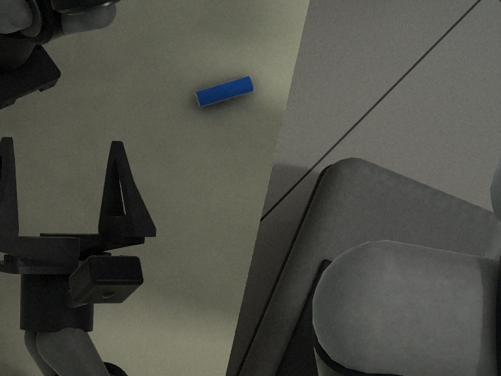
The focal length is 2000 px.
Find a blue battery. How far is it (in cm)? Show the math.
Location: (229, 87)
Opposite edges: (195, 100), (252, 82)
Apparent size = sqrt((252 - 195)**2 + (100 - 82)**2) = 60 px
Actual size ~ 5.1 cm
Depth = focal length * actual size / apparent size = 2000 * 5.1 / 60 = 170.0 cm
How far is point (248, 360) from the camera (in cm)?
225.3
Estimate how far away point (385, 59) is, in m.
2.54
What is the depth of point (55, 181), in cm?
170.9
